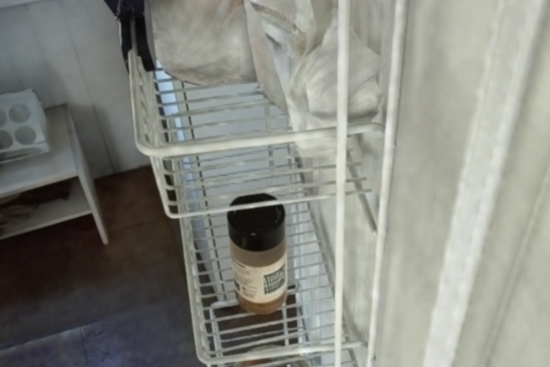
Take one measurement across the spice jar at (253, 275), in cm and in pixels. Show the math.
Actual size ≈ 4.4 cm
Opposite edges: (232, 276), (286, 274)
Size in the image = √((286 - 232)² + (276 - 274)²) = 54 px
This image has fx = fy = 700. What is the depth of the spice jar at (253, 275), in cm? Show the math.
Distance = focal length × actual size / size in the image = 700 × 4.4 / 54 = 57.0 cm
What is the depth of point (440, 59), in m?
0.255
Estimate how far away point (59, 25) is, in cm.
181.0
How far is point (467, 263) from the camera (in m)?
0.282
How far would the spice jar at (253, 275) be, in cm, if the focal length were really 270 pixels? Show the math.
Distance = focal length × actual size / size in the image = 270 × 4.4 / 54 = 22.0 cm
